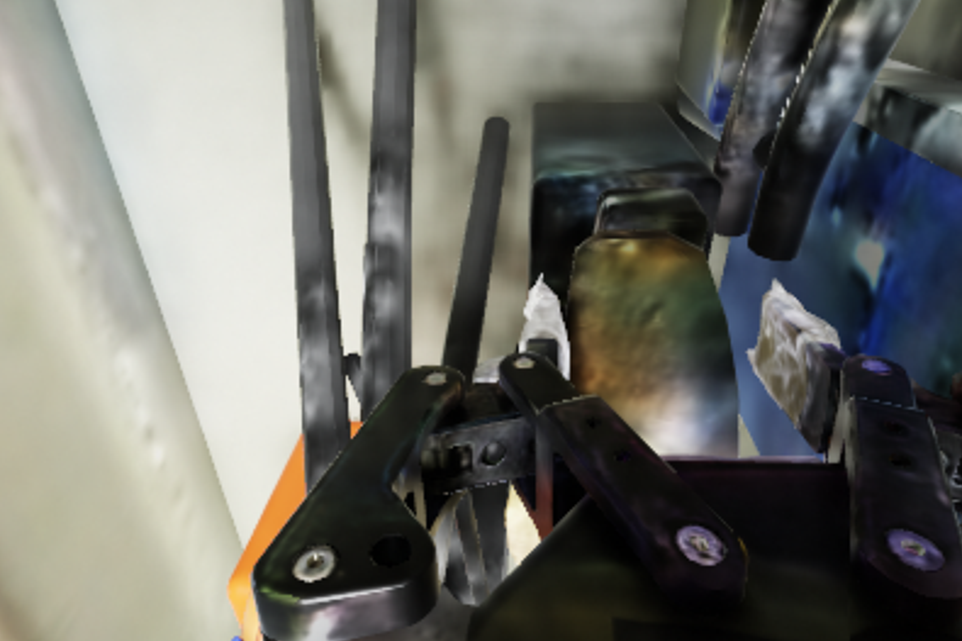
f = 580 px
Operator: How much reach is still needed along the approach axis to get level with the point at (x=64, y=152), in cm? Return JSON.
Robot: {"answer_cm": 7.4}
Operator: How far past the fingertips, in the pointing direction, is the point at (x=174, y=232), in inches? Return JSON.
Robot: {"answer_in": 4.1}
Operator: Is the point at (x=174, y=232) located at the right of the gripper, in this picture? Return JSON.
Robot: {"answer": false}
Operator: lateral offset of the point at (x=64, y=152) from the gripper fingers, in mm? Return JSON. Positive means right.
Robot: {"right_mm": -230}
